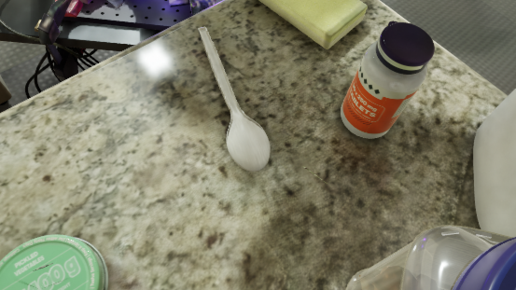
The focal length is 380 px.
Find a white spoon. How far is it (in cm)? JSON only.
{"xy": [254, 145], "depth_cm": 32.1}
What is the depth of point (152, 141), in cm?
32.5
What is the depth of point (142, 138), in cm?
32.5
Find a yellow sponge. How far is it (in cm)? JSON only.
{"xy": [327, 2], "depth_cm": 41.0}
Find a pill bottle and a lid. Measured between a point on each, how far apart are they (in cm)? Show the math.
Pill bottle: pixel (368, 117), depth: about 32.2 cm
Lid: pixel (70, 286), depth: about 24.6 cm
Difference in the image plane: about 23.6 cm
Depth difference = 32.2 - 24.6 = 7.6 cm
Total distance = sqrt(difference in the image plane^2 + depth difference^2) = sqrt(23.6^2 + 7.6^2) = 24.8 cm
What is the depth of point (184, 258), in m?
0.279
